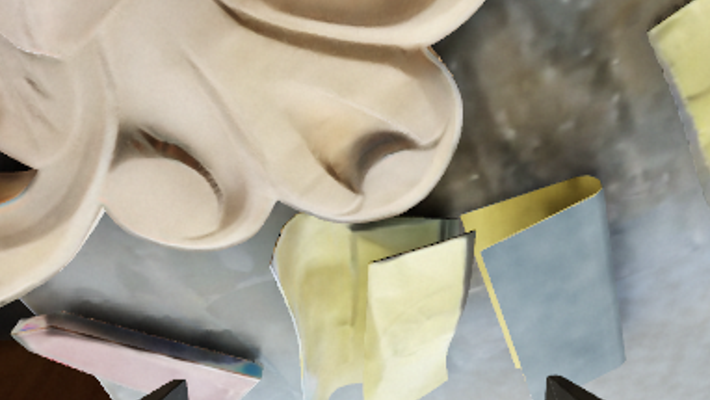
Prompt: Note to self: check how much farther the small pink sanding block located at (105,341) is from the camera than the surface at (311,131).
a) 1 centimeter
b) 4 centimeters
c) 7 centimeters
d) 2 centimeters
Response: c

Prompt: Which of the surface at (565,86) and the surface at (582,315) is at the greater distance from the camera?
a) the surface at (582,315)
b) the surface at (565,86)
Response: a

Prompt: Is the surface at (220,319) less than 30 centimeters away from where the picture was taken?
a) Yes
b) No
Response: a

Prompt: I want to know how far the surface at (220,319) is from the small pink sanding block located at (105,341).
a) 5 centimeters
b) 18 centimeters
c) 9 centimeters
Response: a

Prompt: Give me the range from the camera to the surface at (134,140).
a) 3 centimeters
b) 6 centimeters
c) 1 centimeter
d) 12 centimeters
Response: d

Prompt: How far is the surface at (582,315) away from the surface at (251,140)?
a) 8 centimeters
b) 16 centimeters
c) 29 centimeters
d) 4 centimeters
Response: b

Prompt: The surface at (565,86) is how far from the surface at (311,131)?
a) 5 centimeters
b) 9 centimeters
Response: b

